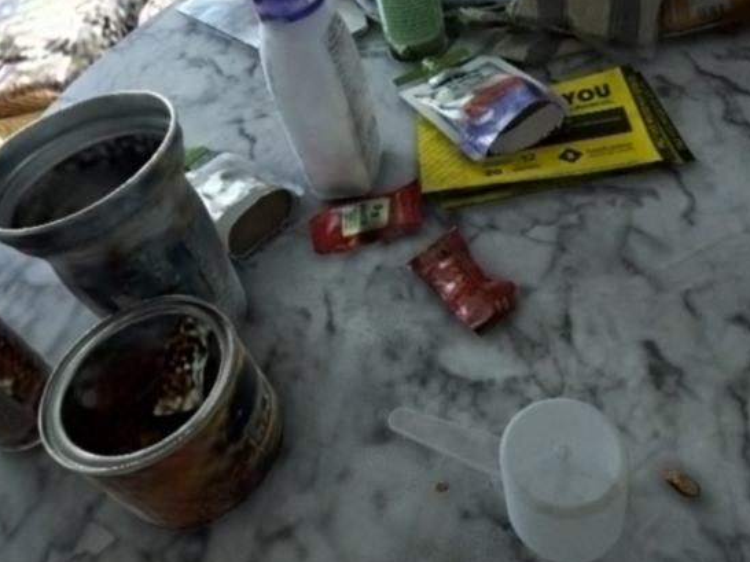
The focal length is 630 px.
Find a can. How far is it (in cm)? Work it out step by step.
Pixel: (103, 381)
Endpoints: (86, 333), (250, 497)
Size in pixels = sqrt((250 - 86)^2 + (497 - 333)^2) = 232 px
Real size: about 10.5 cm
Distance from the camera = focal length * real size / size in pixels = 630 * 10.5 / 232 = 28.5 cm
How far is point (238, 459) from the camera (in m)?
0.268
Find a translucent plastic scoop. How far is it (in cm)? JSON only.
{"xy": [576, 510], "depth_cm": 20.7}
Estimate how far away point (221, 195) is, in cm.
39.5
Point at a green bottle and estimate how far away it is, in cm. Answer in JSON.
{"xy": [412, 22], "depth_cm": 48.0}
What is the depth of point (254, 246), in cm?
39.7
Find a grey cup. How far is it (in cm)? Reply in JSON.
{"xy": [62, 197], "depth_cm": 31.5}
